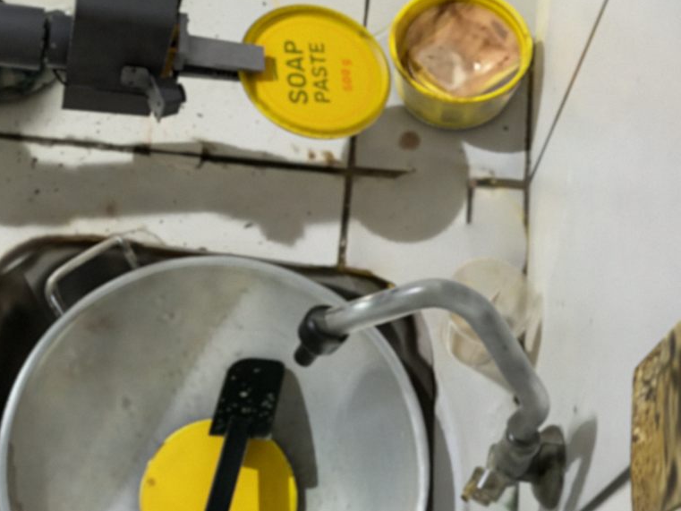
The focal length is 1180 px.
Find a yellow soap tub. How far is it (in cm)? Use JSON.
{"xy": [480, 38], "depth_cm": 104.6}
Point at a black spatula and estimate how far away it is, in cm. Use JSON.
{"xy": [239, 415], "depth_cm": 95.3}
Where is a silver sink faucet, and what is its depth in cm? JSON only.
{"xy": [327, 326], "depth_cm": 63.8}
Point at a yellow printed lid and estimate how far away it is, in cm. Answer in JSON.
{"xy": [326, 98], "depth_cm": 93.3}
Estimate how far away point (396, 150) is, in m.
1.04
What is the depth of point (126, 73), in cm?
90.5
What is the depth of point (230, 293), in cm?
98.1
